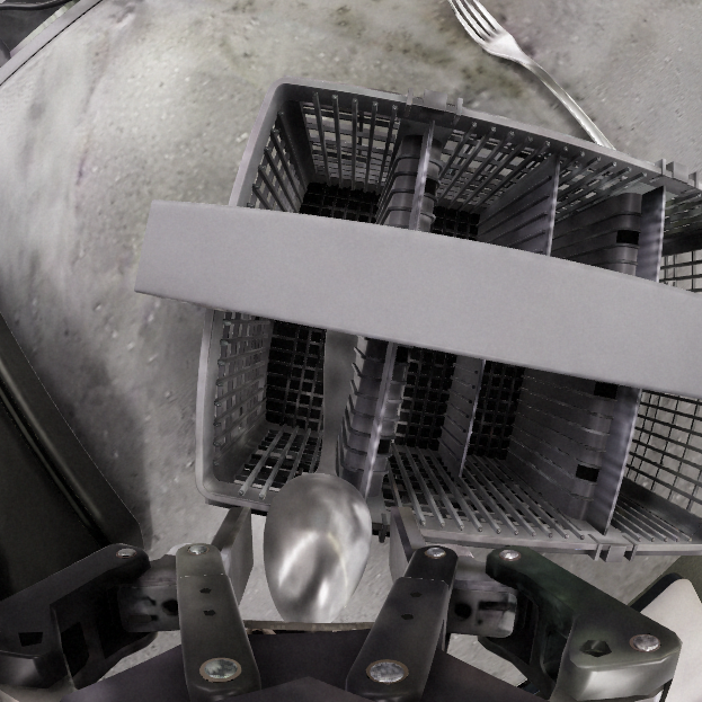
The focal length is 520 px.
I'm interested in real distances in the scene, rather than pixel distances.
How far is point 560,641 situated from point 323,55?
30.8 centimetres

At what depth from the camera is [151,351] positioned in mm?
283

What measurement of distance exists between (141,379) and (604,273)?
26.8cm

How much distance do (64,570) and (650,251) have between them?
22.4 centimetres

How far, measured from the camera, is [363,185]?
27.0cm

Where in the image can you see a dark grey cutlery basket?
(592, 371)

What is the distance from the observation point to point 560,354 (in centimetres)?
7.0

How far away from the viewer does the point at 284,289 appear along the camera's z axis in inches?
2.88

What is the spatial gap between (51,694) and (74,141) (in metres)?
0.307

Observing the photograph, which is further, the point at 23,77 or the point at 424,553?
the point at 23,77

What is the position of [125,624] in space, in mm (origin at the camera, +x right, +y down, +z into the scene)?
(-57, 70, 111)

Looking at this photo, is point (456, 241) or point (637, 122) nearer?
point (456, 241)

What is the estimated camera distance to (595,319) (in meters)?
0.069

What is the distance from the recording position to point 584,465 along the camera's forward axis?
19.9cm

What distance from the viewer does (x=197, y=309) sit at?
28.3 centimetres

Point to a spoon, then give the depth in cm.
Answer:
(304, 552), 14.7 cm

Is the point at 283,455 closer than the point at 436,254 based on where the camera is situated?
No

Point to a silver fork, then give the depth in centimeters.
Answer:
[505, 45], 27.5 centimeters

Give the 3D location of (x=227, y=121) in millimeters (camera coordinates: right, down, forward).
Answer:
(-73, -135, 277)

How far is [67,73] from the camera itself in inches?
10.66
